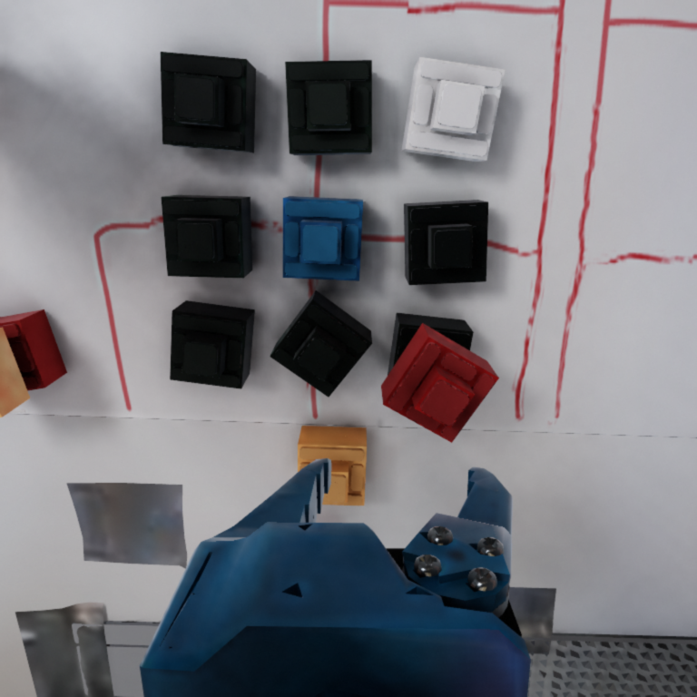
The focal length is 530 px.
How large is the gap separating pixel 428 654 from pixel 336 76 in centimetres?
18.6

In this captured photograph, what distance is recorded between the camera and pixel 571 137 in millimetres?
220

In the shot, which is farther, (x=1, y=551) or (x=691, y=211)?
(x=1, y=551)

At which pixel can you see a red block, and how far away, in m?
[419,380], 0.199 m

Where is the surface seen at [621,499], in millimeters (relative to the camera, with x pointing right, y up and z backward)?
(140, -78, -274)

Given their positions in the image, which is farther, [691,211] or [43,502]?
[43,502]

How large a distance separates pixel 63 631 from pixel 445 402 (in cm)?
27.0

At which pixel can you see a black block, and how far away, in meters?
(323,349), 0.218 meters

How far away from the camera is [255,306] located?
245mm

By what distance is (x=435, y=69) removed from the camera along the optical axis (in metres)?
0.194

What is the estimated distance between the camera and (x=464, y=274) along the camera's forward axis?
217 mm

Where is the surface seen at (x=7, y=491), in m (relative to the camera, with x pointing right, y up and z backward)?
(-0.178, -0.075, -0.278)

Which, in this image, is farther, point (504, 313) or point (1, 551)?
point (1, 551)

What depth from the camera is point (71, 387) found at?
0.259m

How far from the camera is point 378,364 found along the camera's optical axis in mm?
253

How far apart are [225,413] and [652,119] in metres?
0.228

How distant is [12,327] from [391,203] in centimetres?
17.1

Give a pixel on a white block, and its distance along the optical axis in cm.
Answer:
[462,120], 19.0 cm

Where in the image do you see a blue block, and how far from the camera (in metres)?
(323,228), 0.203 metres

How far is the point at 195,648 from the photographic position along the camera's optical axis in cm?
9.0

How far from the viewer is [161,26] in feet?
0.690
